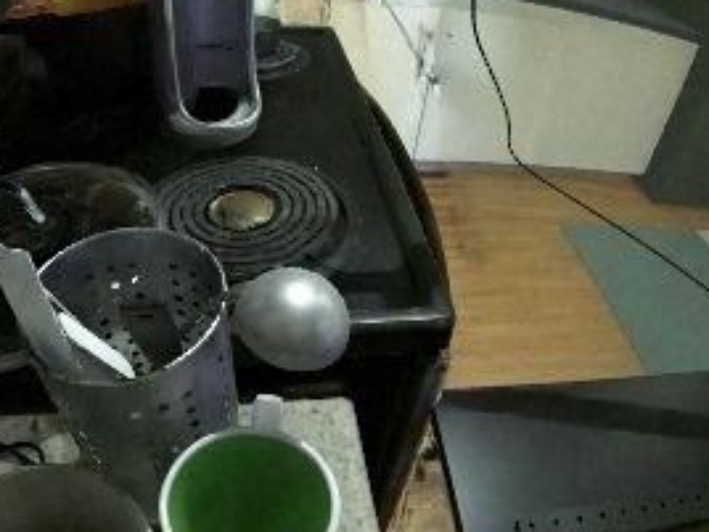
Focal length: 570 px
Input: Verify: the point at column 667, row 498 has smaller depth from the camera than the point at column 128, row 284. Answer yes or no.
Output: no
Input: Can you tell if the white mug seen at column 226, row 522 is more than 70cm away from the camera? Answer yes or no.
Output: no
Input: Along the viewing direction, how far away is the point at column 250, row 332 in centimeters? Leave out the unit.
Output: 25.1
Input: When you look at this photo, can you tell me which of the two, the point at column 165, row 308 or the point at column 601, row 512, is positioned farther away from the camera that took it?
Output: point at column 601, row 512
